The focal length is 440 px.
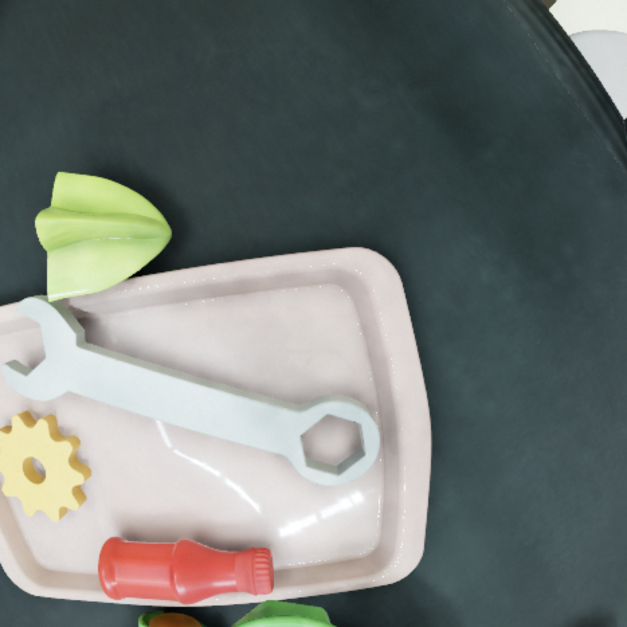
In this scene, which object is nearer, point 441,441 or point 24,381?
point 24,381

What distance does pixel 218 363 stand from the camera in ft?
0.578

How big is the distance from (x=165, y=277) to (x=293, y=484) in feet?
0.329

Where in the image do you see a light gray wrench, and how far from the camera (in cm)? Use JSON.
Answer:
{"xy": [122, 387], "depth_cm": 16.0}

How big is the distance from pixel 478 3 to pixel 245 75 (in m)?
0.125

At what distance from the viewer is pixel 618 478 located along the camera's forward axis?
0.623 ft

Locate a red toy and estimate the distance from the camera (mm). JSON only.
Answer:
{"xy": [189, 568], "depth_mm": 155}

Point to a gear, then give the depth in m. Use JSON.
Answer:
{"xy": [49, 498], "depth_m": 0.166}

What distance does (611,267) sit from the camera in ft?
0.606

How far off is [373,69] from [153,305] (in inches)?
5.52

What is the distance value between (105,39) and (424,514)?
0.870ft

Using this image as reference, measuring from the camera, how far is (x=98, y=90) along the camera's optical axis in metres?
0.172

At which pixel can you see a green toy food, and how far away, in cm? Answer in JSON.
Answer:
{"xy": [97, 212], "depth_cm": 15.1}

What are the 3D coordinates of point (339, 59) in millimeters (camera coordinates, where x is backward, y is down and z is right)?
(-176, -113, 12)

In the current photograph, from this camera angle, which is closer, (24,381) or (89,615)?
(24,381)

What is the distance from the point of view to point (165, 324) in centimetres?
17.5

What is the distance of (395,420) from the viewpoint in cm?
17.1

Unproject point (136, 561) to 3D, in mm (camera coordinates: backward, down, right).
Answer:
(-155, 103, -74)

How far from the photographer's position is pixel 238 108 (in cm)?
17.5

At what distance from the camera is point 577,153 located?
182 millimetres
